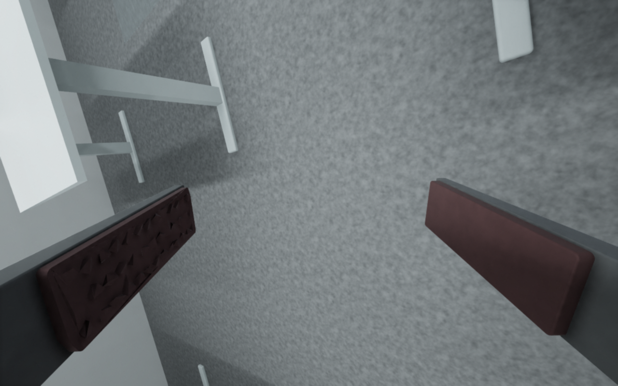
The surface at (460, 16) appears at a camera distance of 76.5 cm.
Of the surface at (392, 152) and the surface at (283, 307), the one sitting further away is the surface at (283, 307).
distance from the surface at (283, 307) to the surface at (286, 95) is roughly 126.8 cm
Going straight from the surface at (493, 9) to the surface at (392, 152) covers 50.4 cm.
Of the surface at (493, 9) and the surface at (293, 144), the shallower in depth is the surface at (493, 9).
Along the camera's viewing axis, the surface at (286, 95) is 118.7 cm out.
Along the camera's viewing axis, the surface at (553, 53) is 67.4 cm out.
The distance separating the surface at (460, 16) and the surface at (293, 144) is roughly 79.6 cm.
